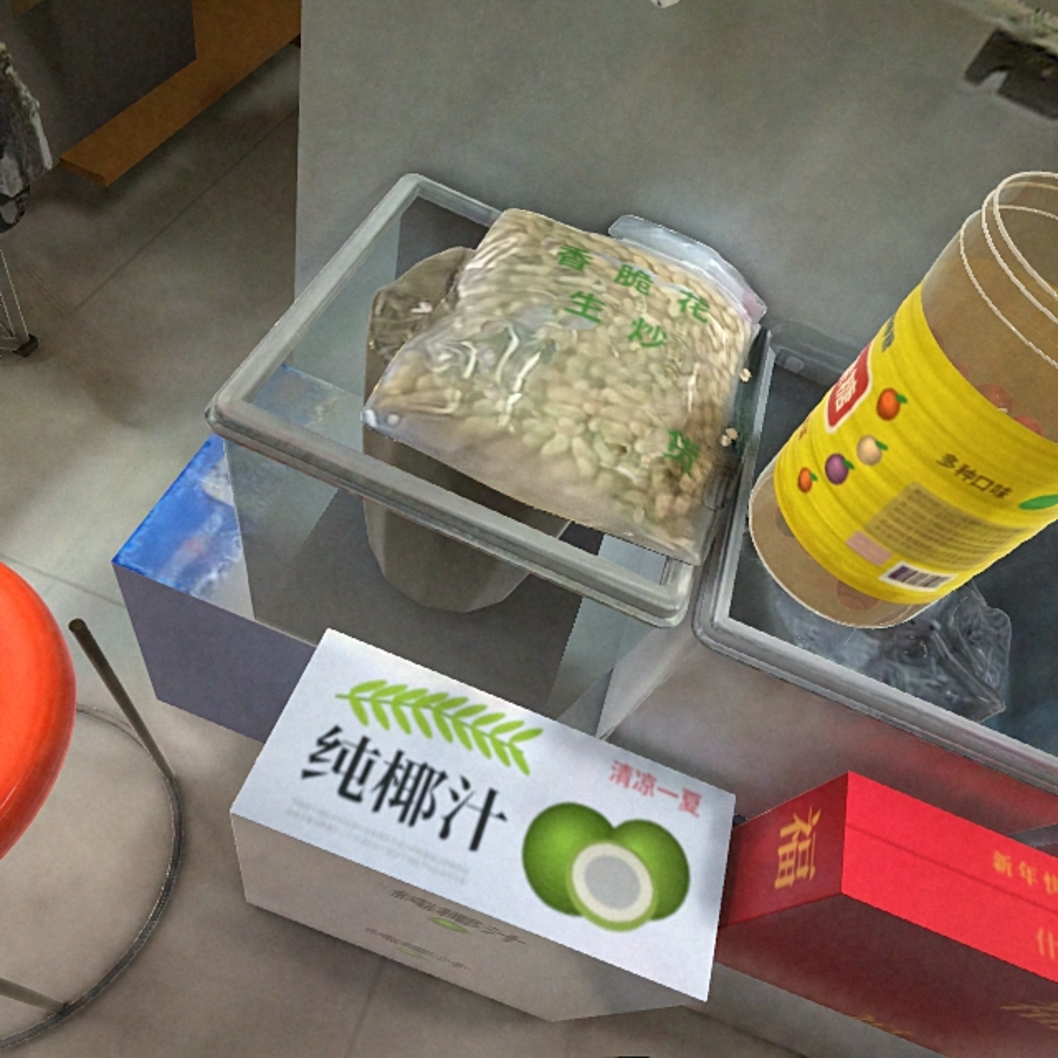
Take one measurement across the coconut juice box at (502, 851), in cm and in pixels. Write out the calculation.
Real span ≈ 35.5 cm
Opposite edges: (260, 753), (715, 939)
Span in pixels = √((715 − 260)² + (939 − 753)²) = 492 px
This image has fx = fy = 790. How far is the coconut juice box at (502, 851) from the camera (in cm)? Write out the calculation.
Distance = focal length × real span / span in pixels = 790 × 35.5 / 492 = 57.0 cm
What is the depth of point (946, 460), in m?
0.37
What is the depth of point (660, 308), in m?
0.55
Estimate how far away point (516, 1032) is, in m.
0.85
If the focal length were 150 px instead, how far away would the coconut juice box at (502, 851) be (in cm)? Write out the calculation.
Distance = focal length × real span / span in pixels = 150 × 35.5 / 492 = 10.8 cm
